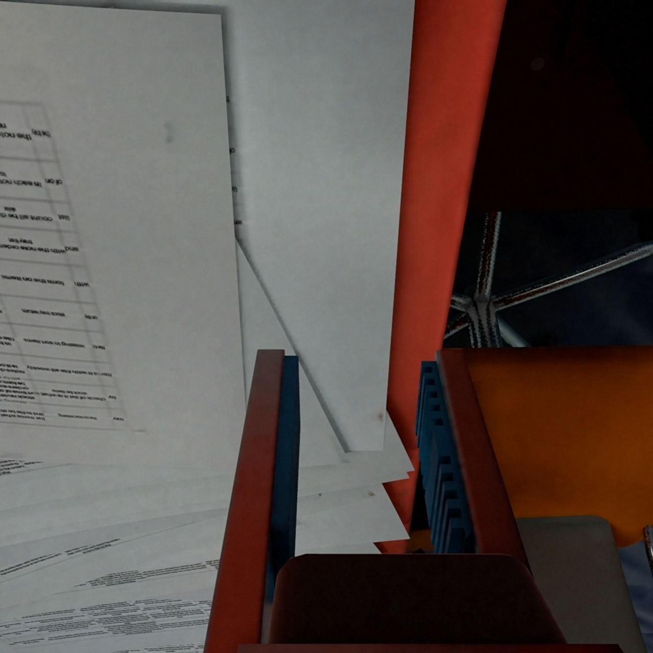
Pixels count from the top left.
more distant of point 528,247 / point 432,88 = point 528,247
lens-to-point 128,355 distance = 26.6 cm
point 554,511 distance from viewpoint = 98.9 cm
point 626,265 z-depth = 124.8 cm
